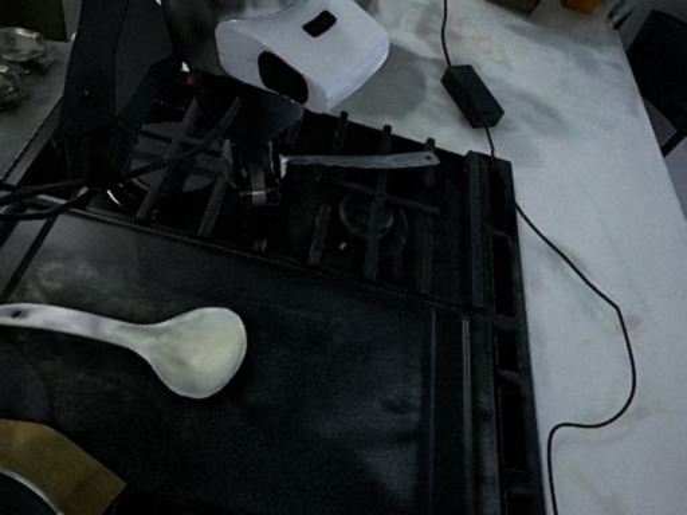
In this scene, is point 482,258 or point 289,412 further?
point 482,258

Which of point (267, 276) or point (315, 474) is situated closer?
point (315, 474)

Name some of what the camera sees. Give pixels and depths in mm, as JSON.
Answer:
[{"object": "power adapter", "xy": [475, 99], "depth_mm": 800}, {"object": "stove grate", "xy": [219, 189], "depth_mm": 562}, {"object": "white serving spoon", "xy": [187, 360], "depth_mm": 449}, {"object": "silver ladle", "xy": [376, 162], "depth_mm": 643}]

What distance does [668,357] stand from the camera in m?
0.65

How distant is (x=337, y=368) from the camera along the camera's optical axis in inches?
19.14

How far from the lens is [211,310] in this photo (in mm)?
464

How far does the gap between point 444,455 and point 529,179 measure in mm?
460

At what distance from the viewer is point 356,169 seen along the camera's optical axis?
2.346 feet

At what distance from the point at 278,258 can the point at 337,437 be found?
0.19 metres

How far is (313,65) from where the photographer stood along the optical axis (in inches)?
10.65

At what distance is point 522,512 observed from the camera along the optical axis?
476mm

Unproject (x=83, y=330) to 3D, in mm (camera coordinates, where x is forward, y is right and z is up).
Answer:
(419, -205, -58)

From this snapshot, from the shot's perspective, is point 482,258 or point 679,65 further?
point 679,65

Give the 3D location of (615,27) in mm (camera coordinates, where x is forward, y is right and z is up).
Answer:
(1154, 591, 500)

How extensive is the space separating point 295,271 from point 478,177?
1.006 ft

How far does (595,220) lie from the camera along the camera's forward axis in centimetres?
76.6

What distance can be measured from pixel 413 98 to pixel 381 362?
1.533ft

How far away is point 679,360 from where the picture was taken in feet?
2.15
